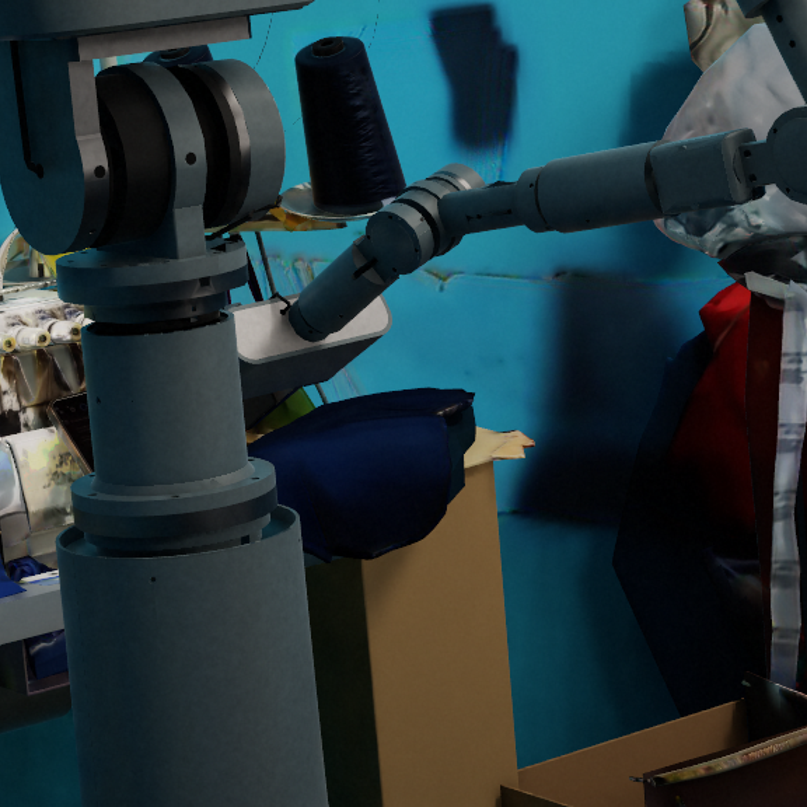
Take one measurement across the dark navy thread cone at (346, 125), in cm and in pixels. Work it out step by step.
True size ≈ 7.5 cm
Edges: (305, 138), (385, 114)
Apparent size = √((385 − 305)² + (138 − 114)²) = 84 px
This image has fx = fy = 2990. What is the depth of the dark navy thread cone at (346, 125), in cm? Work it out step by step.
Depth = focal length × true size ÷ apparent size = 2990 × 7.5 ÷ 84 = 267.0 cm
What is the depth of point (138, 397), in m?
1.91
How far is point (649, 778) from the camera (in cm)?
253.4
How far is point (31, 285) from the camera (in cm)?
246.6
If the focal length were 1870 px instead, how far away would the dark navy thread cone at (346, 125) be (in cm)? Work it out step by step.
Depth = focal length × true size ÷ apparent size = 1870 × 7.5 ÷ 84 = 167.0 cm
